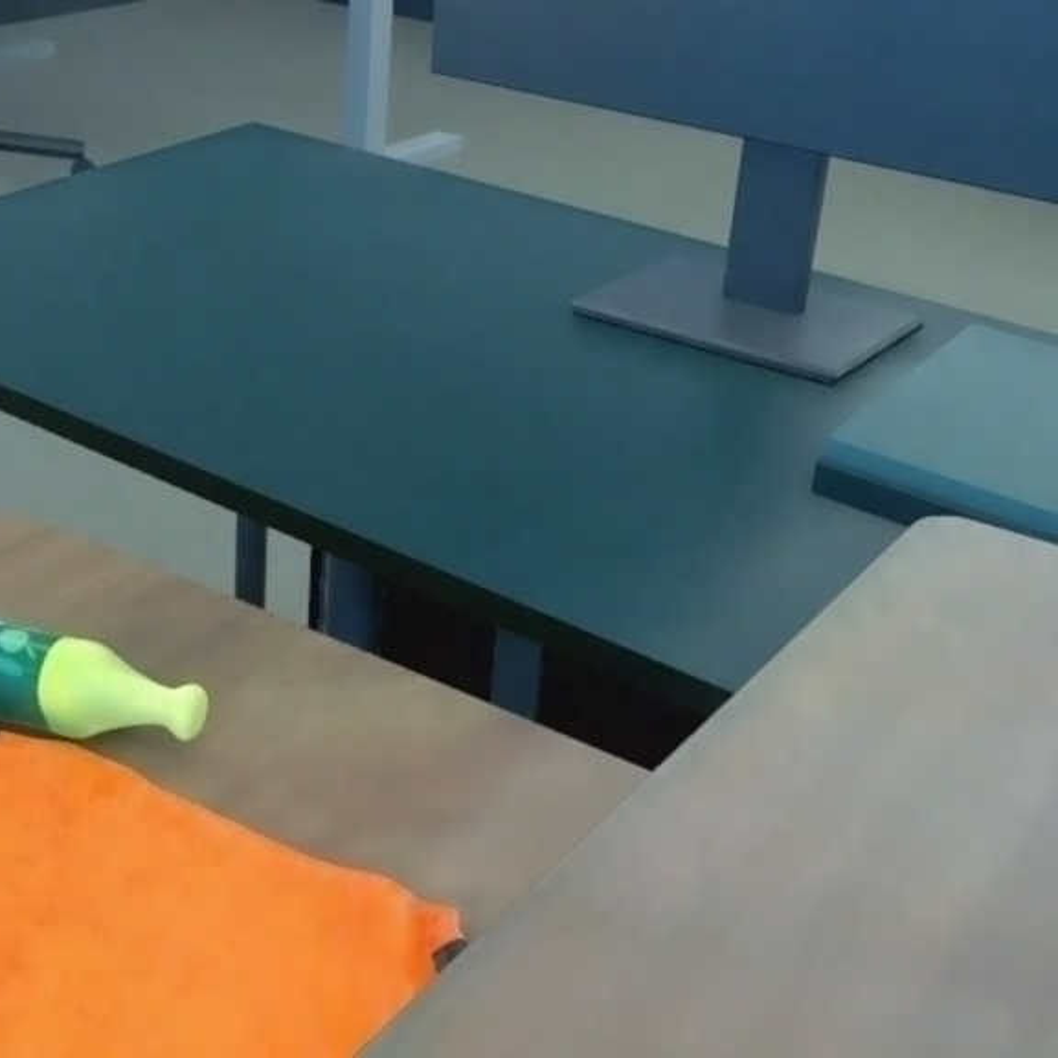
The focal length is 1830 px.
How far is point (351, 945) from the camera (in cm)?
52.8
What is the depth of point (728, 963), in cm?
33.6
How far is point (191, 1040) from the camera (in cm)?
49.0
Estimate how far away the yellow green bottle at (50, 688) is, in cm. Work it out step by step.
Real size ≈ 3.2 cm
Edges: (42, 728), (63, 635)
Size in pixels = sqrt((63 - 42)^2 + (728 - 635)^2) = 95 px
Distance = focal length * real size / size in pixels = 1830 * 3.2 / 95 = 61.6 cm
